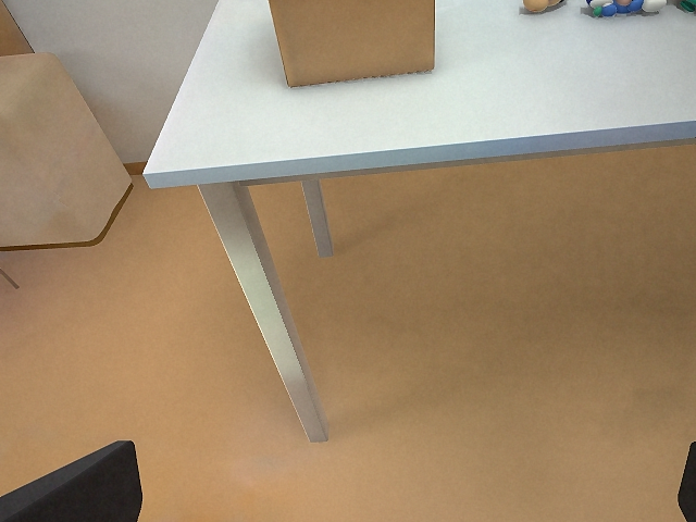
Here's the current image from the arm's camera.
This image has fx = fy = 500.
Distance from camera: which is greater, the spot at pixel (53, 495) or the spot at pixel (306, 64)?
spot at pixel (306, 64)

From the camera's point of view, is the spot at pixel (308, 73) or the spot at pixel (117, 508) farther away?
spot at pixel (308, 73)

is the spot at pixel (26, 487) behind the spot at pixel (286, 22) depth-wise
No

What distance separates the spot at pixel (306, 64) from the spot at pixel (26, 487)? Answer in metres. A rough figure will do. Digits only.
0.50

i need the depth for the spot at pixel (300, 29)
Answer in metres. A rough figure will do. Digits only.
0.49

What distance is there between the spot at pixel (300, 29) and the spot at pixel (53, 495)? Answer in metres. A rough figure will do. Digits only.
0.49

